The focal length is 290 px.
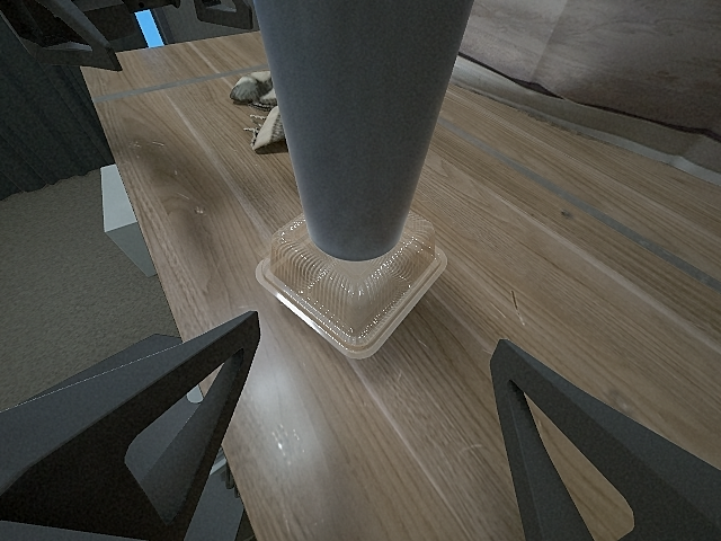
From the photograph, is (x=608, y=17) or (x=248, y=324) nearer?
(x=248, y=324)

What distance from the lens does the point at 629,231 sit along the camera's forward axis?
35.4cm

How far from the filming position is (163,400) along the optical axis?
0.07 m

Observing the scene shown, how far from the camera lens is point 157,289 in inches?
50.38

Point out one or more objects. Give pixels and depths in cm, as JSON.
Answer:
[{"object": "clear clamshell container", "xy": [348, 300], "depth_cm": 18.7}]

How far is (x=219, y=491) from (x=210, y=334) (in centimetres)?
82.4

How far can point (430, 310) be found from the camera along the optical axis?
279mm

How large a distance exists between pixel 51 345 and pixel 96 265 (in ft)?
1.26

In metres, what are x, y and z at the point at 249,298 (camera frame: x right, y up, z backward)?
(-0.107, -0.027, -0.280)

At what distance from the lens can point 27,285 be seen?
1265 millimetres

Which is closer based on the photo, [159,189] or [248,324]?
[248,324]

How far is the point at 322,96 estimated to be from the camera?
0.11 meters

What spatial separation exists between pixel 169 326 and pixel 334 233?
1281mm

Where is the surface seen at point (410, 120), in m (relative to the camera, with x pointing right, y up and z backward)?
(0.021, 0.062, -0.121)

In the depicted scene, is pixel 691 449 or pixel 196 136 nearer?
pixel 691 449

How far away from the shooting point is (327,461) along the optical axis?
205mm

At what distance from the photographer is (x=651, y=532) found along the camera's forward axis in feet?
0.17

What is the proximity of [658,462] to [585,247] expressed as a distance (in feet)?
1.16
